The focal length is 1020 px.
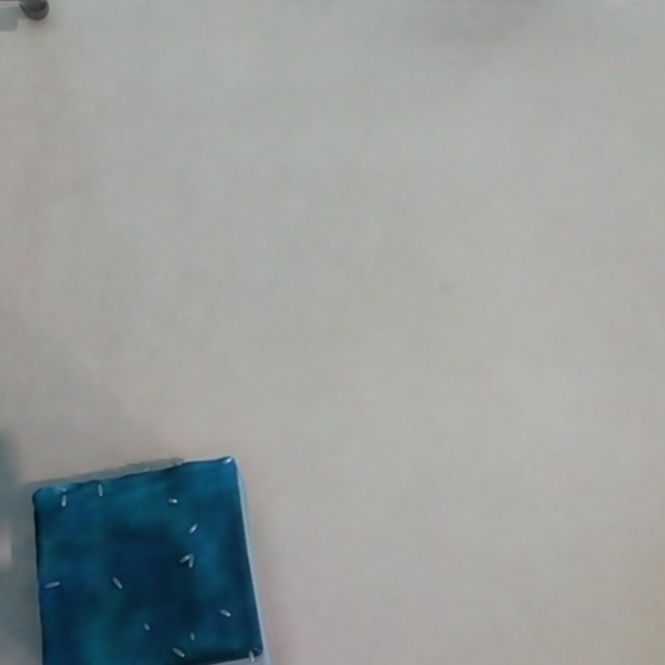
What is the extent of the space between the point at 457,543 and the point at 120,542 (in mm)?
118

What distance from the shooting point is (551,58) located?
1.415 feet

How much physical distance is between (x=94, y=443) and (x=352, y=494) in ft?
0.302

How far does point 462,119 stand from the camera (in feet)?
1.370

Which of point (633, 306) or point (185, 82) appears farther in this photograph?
point (185, 82)

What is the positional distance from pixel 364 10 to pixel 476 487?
0.216 metres

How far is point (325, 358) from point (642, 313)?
11.8cm

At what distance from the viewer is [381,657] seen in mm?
328

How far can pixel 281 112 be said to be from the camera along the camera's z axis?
41.8 cm

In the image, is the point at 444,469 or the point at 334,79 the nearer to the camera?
the point at 444,469

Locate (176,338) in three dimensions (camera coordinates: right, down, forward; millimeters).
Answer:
(-57, 2, 374)

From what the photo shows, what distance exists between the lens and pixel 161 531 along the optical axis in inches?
11.14

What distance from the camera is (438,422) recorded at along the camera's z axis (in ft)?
1.186

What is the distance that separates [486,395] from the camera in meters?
0.366

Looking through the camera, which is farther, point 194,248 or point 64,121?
point 64,121

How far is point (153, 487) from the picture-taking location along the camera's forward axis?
0.944 ft

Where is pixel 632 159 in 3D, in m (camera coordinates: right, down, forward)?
(0.119, -0.069, 0.410)
